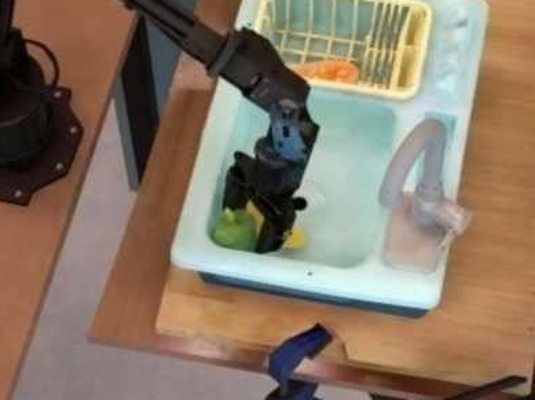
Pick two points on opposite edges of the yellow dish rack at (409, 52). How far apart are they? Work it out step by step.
True size: about 18.6 cm
Edge pixels: (253, 26), (426, 52)
Size in pixels = sqrt((426 - 253)^2 + (52 - 26)^2) = 175 px
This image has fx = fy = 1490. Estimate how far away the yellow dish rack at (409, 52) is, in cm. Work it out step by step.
Depth = focal length * true size / size in pixels = 1490 * 18.6 / 175 = 158.4 cm
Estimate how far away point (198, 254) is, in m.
1.443
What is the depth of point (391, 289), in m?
1.427
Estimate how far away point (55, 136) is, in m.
1.642
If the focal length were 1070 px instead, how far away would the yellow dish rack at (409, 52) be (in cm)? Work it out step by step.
Depth = focal length * true size / size in pixels = 1070 * 18.6 / 175 = 113.7 cm
